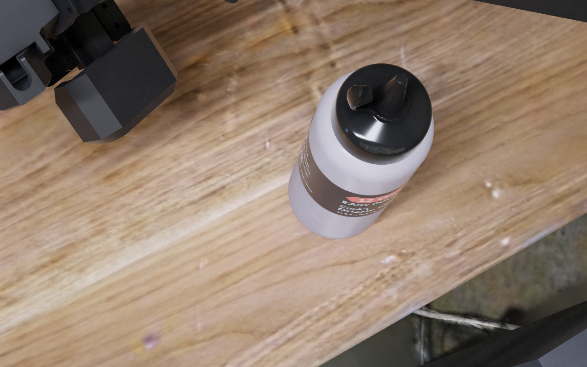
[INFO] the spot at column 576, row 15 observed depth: 29.5 cm.
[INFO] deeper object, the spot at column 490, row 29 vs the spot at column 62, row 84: The spot at column 490, row 29.
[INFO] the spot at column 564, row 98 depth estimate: 66.8 cm.
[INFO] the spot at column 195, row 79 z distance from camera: 64.3 cm.
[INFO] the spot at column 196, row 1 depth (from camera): 65.8 cm.
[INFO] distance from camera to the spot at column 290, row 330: 60.5 cm.
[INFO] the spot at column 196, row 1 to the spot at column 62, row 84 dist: 18.2 cm.
